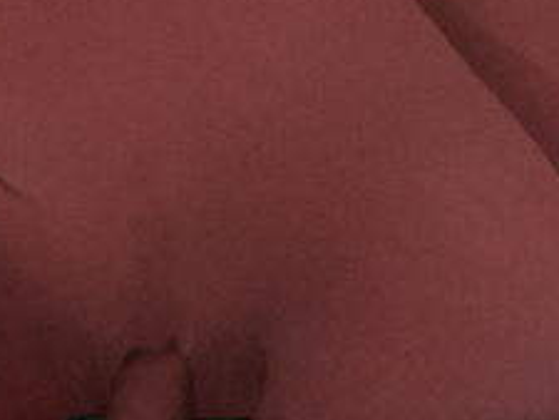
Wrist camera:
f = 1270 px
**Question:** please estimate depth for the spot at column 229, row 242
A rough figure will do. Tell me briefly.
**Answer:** It's roughly 16 cm from the lens.

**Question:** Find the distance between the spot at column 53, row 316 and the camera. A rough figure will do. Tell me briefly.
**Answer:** 15 cm.

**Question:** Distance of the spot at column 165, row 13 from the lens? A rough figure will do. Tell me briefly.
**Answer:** Depth: 18 cm.

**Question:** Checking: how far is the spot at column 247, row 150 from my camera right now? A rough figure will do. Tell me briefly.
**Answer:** Close to 17 cm.

